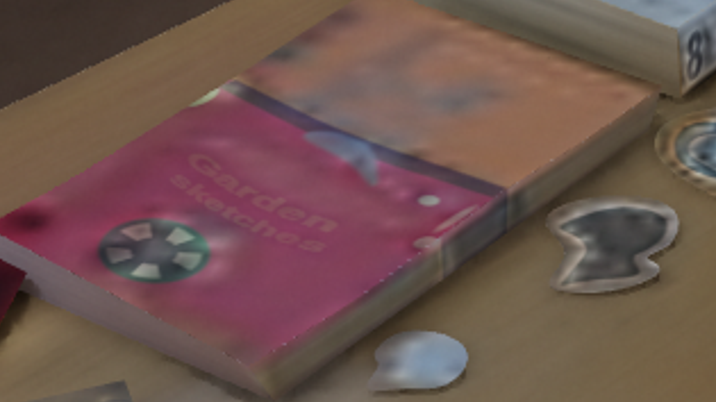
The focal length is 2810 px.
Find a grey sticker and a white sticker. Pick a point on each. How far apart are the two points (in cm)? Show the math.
Grey sticker: at (608, 228), depth ≈ 110.8 cm
White sticker: at (428, 350), depth ≈ 104.2 cm
Offset in the image plane ≈ 7.4 cm
Depth offset = 110.8 − 104.2 = 6.6 cm
Distance = √(offset in the image plane² + depth offset²) = √(7.4² + 6.6²) = 9.9 cm
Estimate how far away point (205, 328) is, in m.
1.033
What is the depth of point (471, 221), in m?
1.093
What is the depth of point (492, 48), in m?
1.206
